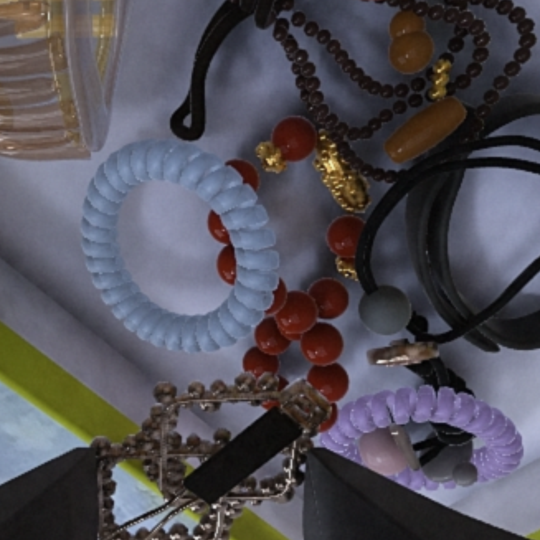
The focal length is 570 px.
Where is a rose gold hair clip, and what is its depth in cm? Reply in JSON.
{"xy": [251, 450], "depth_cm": 7.6}
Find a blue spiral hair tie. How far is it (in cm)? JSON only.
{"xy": [207, 337], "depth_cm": 13.3}
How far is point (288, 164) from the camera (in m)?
0.14
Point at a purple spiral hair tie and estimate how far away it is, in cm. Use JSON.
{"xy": [502, 458], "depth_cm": 15.7}
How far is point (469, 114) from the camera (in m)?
0.12
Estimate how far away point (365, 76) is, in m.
0.12
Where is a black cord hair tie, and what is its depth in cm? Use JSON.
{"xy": [380, 304], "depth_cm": 13.6}
